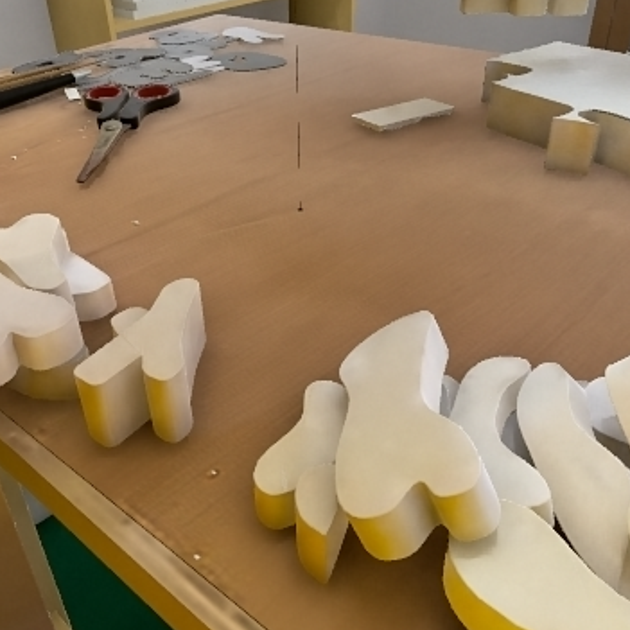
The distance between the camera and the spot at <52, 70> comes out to 0.537 meters.
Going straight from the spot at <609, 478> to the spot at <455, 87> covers 0.395 meters.
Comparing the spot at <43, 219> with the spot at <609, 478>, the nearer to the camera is the spot at <609, 478>.
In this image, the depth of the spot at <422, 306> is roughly 0.263 meters.
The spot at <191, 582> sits 0.165 meters from the camera.
